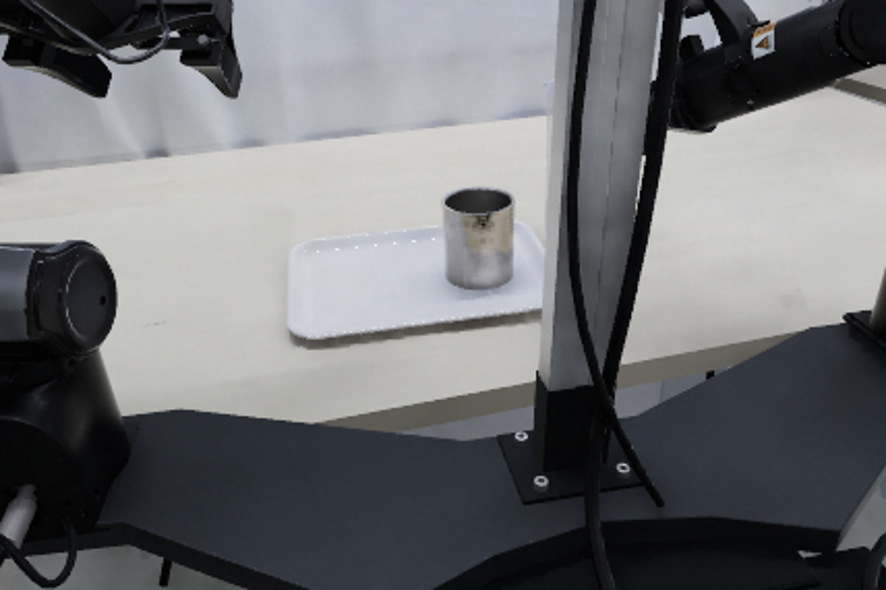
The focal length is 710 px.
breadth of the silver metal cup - 6.6 centimetres
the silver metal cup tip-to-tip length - 10.5 centimetres
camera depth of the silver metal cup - 65.7 centimetres
